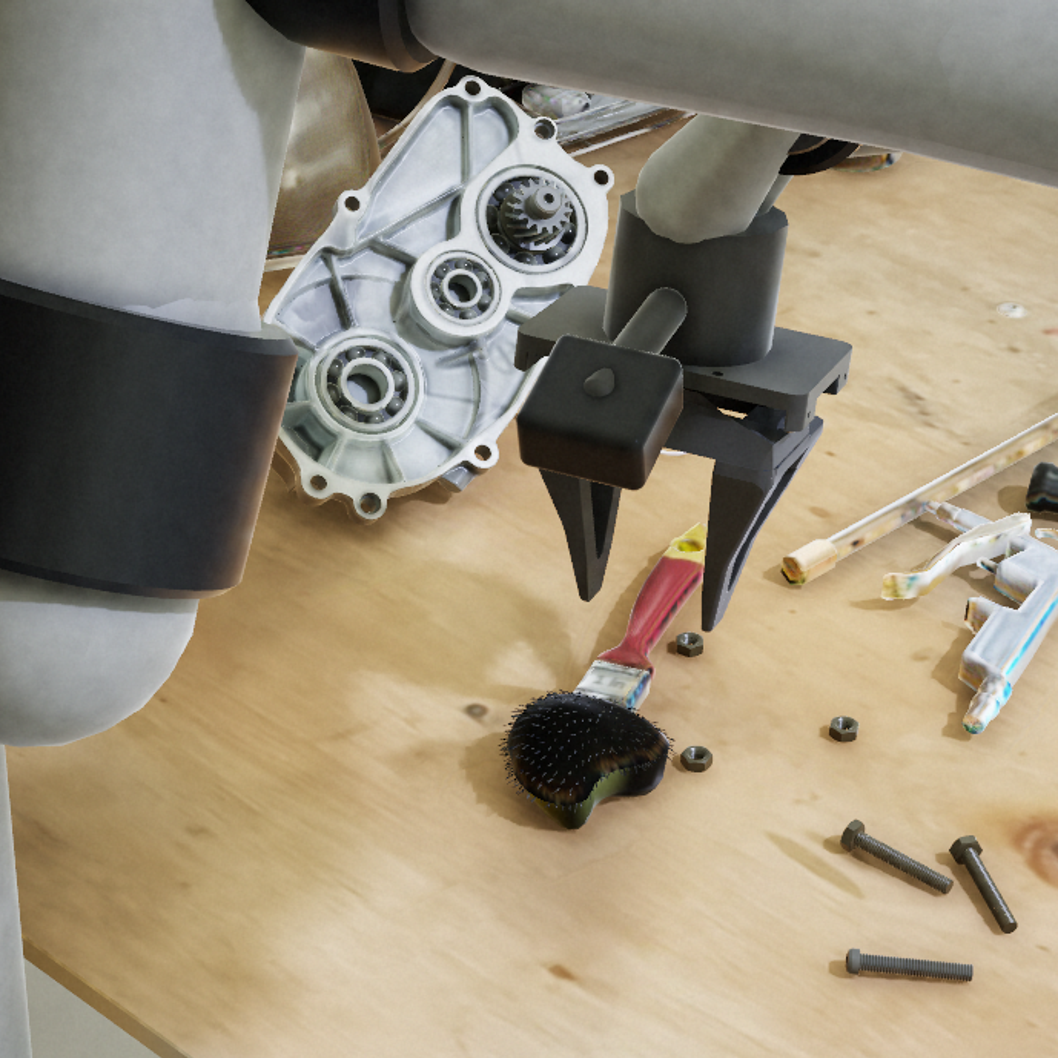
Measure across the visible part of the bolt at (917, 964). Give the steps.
Real span ≈ 4.1 cm
Edges: (846, 960), (973, 968)
Apparent span = sqrt((973 - 846)^2 + (968 - 960)^2) = 127 px
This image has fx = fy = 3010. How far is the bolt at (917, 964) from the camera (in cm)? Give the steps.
Depth = focal length * real span / apparent span = 3010 * 4.1 / 127 = 97.2 cm
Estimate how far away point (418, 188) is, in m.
1.228
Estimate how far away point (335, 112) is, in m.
1.368
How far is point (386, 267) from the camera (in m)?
1.216
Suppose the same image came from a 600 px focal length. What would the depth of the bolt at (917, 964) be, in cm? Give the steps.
Depth = focal length * real span / apparent span = 600 * 4.1 / 127 = 19.4 cm
